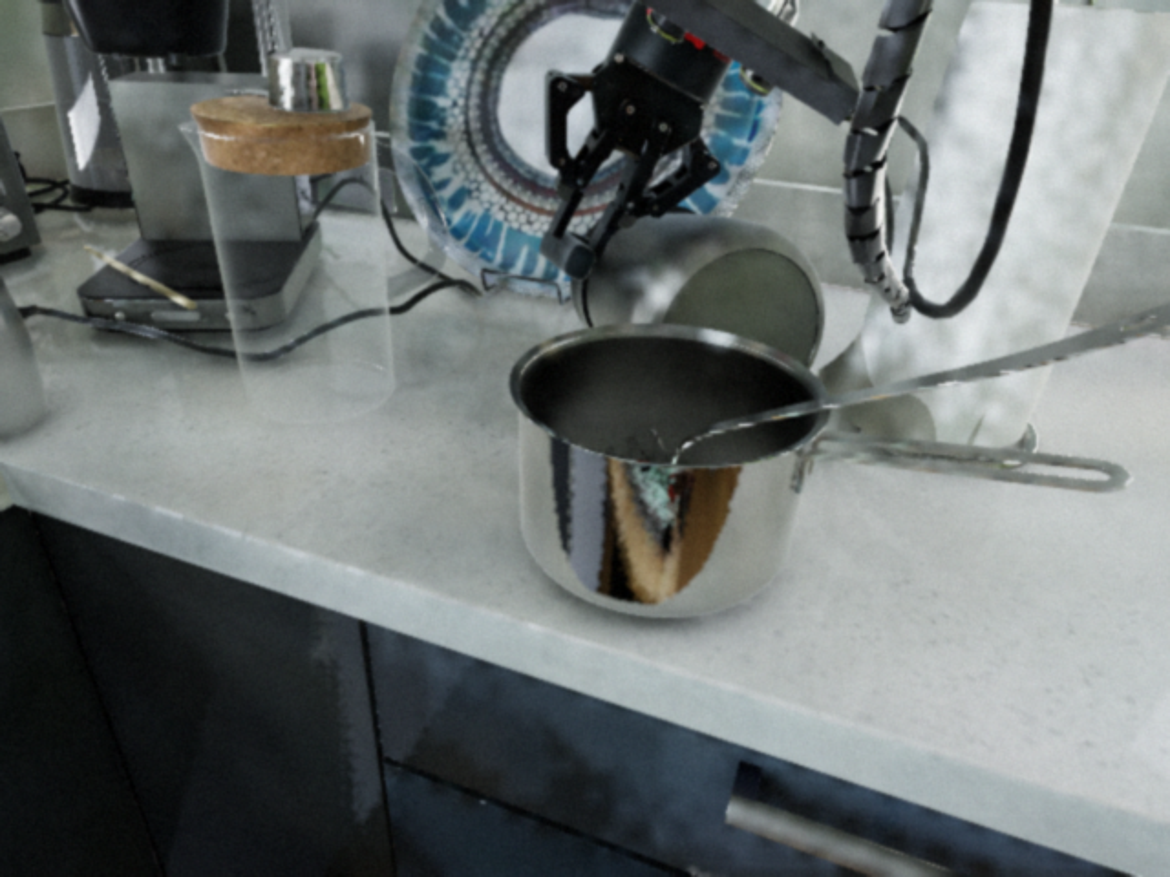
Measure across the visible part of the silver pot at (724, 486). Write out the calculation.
Actual size: about 28.0 cm
Edge pixels: (519, 470), (1127, 470)
Size in pixels = 1127 - 519 = 608 px
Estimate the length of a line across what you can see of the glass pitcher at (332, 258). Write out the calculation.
Actual size: about 19.7 cm
Edge pixels: (302, 137), (370, 411)
Size in pixels = sqrt((370 - 302)^2 + (411 - 137)^2) = 282 px
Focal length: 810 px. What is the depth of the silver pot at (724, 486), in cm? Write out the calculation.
Depth = focal length * actual size / size in pixels = 810 * 28.0 / 608 = 37.3 cm
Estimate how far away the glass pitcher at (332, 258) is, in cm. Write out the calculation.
Depth = focal length * actual size / size in pixels = 810 * 19.7 / 282 = 56.6 cm
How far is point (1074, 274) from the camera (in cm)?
51.4
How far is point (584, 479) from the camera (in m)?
0.392
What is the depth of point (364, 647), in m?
0.520
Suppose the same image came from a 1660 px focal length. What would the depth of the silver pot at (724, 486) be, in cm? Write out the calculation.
Depth = focal length * actual size / size in pixels = 1660 * 28.0 / 608 = 76.4 cm
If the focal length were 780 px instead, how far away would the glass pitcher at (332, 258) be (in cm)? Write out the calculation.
Depth = focal length * actual size / size in pixels = 780 * 19.7 / 282 = 54.5 cm
